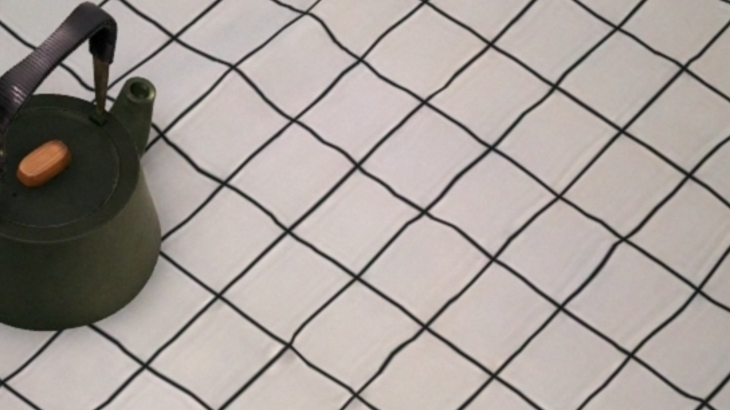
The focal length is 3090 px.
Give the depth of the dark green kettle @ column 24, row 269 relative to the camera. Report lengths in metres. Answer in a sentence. The camera is 1.29 m from the dark green kettle @ column 24, row 269.
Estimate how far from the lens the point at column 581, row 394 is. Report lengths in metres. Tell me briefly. 1.31 m from the camera.
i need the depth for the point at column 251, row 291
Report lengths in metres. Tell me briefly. Approximately 1.34 m.
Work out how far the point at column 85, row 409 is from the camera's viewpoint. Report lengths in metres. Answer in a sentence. That's 1.30 m.
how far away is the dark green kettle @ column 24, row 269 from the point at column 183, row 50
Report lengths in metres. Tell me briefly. Roughly 0.17 m in a straight line.
